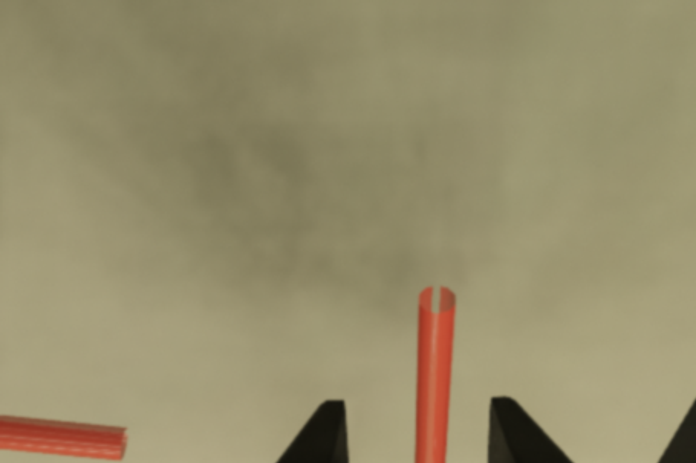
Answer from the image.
Say how far the tool tip is from the red rod at (69, 443).
0.063 m.
How far is pixel (34, 240) laterally from where the fingertips are?
0.054 m to the left.
Relative to my fingertips, how far to the side is pixel (221, 265)?
0.028 m to the left.
How far ahead of your fingertips is pixel (221, 265), counting only the way the gripper faces?
0.012 m.
Is pixel (169, 387) still farther away than 0.04 m along the line the tool tip is pointing?
No.
